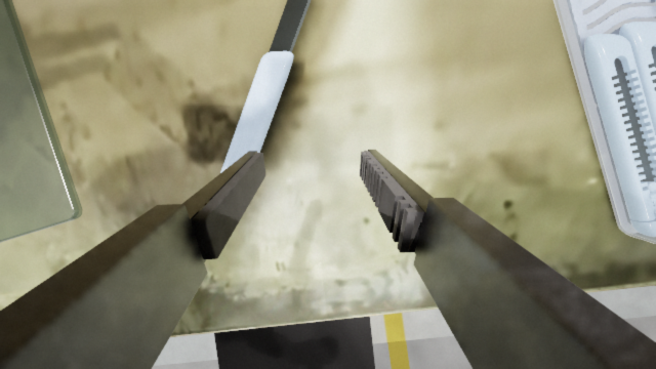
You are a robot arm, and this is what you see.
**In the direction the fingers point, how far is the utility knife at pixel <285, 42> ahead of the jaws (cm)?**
10.3 centimetres

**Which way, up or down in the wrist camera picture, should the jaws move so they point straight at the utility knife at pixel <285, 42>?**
Up

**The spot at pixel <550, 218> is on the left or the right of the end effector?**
Right

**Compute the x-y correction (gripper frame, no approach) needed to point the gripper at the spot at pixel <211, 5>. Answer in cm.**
Left: 8.4 centimetres; up: 9.7 centimetres

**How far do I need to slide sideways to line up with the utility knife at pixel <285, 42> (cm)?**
Left: 2.1 centimetres

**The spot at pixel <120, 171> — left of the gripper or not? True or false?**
True

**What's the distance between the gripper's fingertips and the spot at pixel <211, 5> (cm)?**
18.5 centimetres

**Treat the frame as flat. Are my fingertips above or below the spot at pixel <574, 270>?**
Above

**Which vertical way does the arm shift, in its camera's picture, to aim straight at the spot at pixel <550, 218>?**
Down

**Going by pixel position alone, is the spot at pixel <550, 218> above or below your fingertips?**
Below

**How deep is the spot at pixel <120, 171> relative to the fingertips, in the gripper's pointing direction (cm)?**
8.9 centimetres

